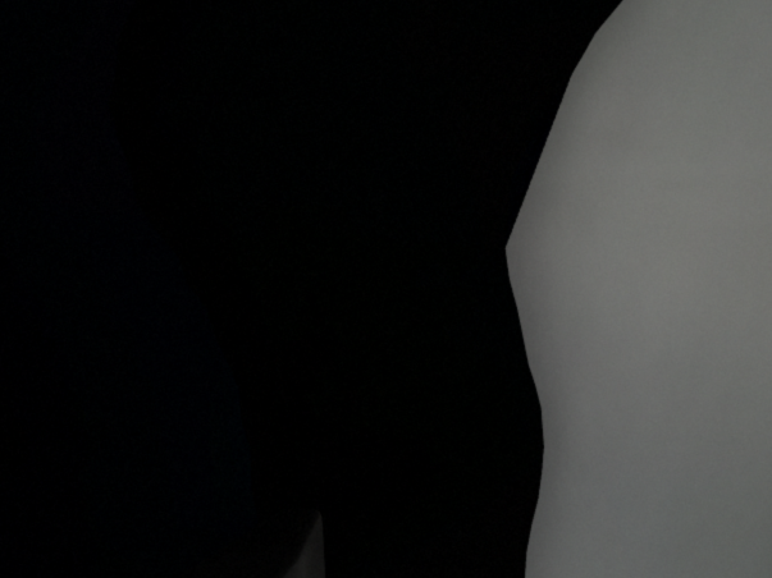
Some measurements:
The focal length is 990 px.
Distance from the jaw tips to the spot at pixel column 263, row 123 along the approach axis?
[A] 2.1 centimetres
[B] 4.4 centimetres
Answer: A
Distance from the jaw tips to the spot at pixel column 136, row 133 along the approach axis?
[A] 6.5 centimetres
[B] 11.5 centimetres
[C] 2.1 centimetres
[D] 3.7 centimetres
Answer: C
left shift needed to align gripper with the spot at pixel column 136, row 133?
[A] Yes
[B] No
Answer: A
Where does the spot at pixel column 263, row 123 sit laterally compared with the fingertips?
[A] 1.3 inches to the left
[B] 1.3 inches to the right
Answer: A
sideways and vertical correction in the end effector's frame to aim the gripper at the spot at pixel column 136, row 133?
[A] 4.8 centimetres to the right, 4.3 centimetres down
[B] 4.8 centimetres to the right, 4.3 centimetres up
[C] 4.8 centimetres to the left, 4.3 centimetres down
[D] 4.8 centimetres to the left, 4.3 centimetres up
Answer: D
